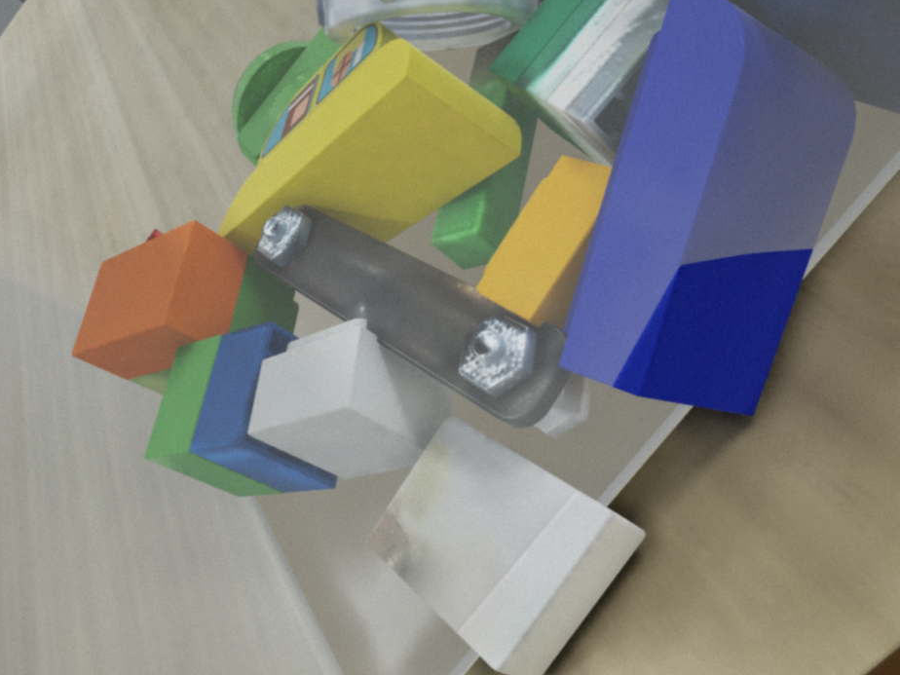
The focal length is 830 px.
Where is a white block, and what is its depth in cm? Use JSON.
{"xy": [583, 561], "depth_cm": 14.1}
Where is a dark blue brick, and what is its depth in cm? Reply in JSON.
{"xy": [733, 318], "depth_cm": 13.7}
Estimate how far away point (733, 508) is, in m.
0.143
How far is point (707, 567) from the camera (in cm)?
14.2
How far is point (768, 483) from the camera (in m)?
0.141
